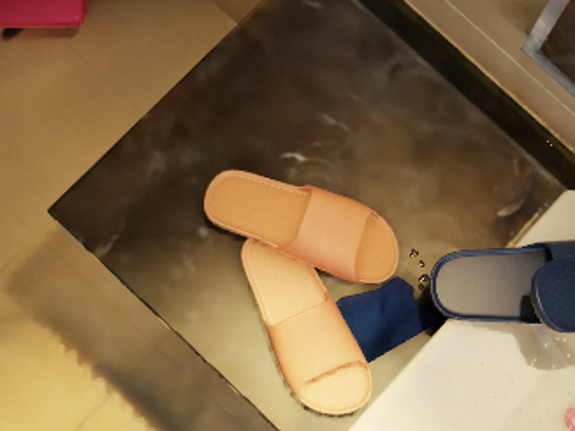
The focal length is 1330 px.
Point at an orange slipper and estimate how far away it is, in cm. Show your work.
Location: (298, 224)
Endpoints: (211, 181), (398, 260)
Span in the image = sqrt((398 - 211)**2 + (260 - 181)**2) = 203 px
Actual span ~ 27.0 cm
Depth = focal length * actual span / span in the image = 1330 * 27.0 / 203 = 176.9 cm
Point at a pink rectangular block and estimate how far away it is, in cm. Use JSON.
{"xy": [48, 11], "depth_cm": 235.8}
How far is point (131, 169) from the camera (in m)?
1.783
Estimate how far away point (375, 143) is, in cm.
182.0
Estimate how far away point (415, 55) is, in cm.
185.1
